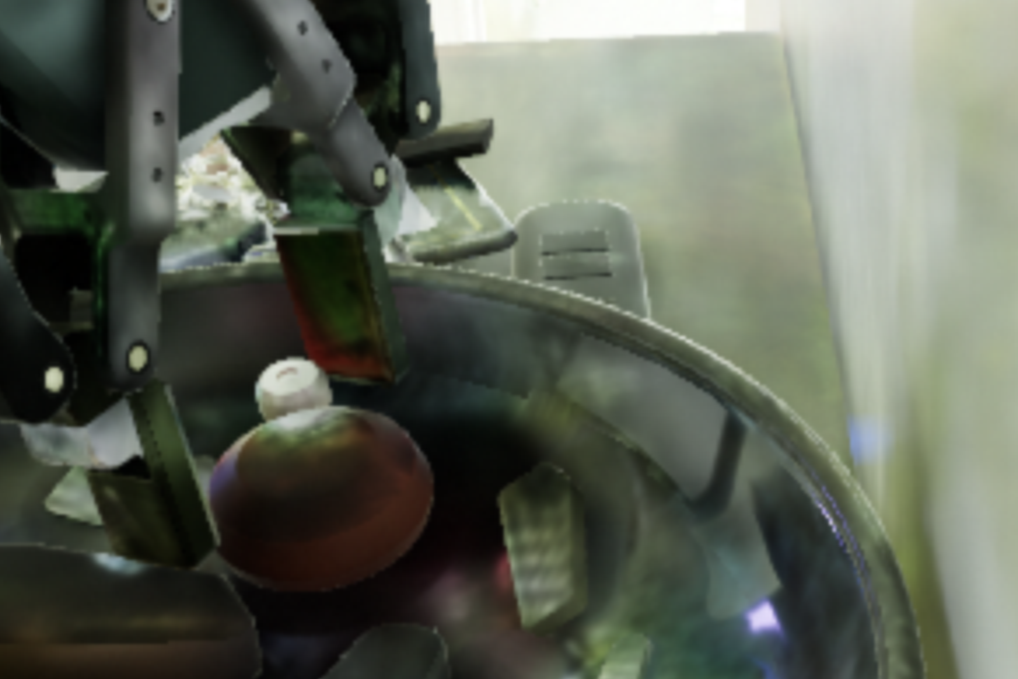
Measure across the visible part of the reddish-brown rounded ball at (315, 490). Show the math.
Real span ≈ 4.3 cm
Opposite edges: (230, 446), (415, 542)
Span in pixels = √((415 - 230)² + (542 - 446)²) = 208 px
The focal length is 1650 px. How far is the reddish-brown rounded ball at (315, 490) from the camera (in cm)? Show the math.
Distance = focal length × real span / span in pixels = 1650 × 4.3 / 208 = 34.1 cm
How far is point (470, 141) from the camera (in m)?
0.464
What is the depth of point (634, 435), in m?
0.327
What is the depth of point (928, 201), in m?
0.259
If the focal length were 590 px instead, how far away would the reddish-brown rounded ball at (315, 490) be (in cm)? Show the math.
Distance = focal length × real span / span in pixels = 590 × 4.3 / 208 = 12.2 cm
